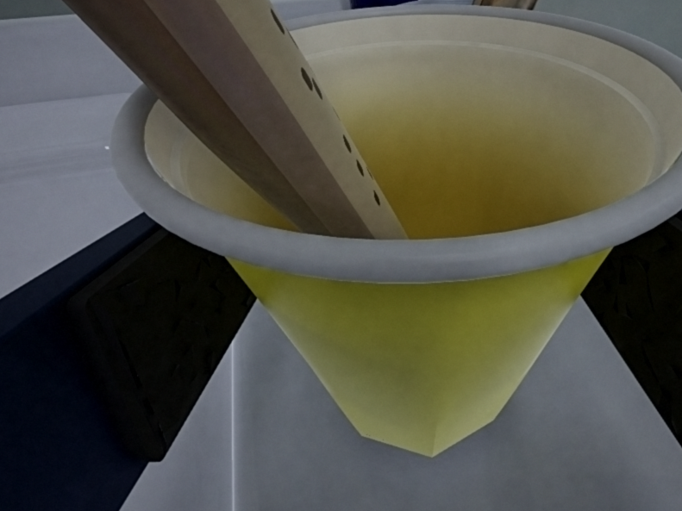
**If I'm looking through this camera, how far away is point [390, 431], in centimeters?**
8.3 cm

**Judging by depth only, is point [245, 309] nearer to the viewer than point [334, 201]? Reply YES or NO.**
NO

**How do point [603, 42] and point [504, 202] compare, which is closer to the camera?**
Point [603, 42]

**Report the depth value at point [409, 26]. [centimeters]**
7.9 cm

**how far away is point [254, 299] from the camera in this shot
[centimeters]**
8.6 cm

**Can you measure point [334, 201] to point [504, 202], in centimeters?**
6.0 cm

